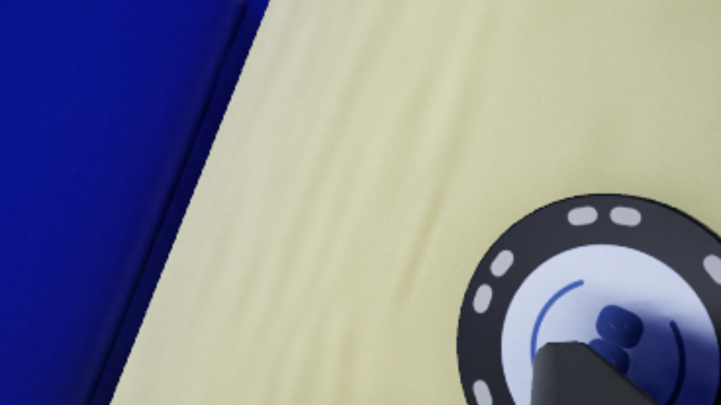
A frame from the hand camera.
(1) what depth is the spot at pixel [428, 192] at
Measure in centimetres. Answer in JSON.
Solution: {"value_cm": 13.8}
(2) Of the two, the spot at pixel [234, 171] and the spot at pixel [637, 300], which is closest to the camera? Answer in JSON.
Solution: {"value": "spot at pixel [637, 300]"}
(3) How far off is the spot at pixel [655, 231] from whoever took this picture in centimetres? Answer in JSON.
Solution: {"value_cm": 11.9}
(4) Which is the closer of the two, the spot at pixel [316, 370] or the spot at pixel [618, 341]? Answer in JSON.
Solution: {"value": "spot at pixel [618, 341]"}
